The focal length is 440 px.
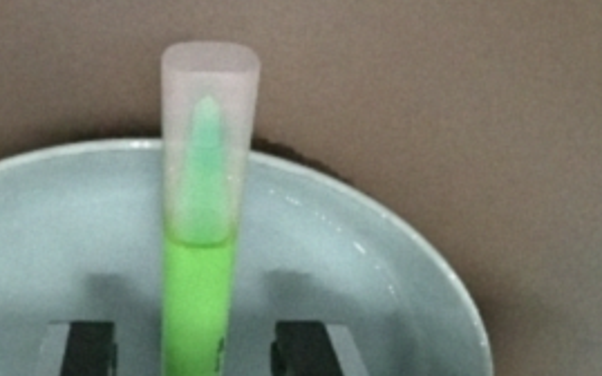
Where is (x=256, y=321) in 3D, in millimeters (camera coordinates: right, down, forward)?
(-16, 39, 134)

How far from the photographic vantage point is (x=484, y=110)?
0.421ft

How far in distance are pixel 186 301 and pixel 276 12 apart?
2.62 inches

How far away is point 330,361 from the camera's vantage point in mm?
98

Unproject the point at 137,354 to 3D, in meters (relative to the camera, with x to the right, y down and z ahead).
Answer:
(-0.051, 0.051, 0.129)

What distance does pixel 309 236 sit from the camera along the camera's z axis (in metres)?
0.12

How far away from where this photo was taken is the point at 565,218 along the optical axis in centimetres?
15.1

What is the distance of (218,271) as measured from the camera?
8.7 cm

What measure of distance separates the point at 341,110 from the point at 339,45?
0.02m

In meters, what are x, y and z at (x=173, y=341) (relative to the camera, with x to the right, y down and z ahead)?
(-0.030, 0.034, 0.097)

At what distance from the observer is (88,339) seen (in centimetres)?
8.6

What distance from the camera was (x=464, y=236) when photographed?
0.477ft

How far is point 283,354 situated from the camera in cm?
10.3

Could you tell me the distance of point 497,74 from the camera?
0.12 meters
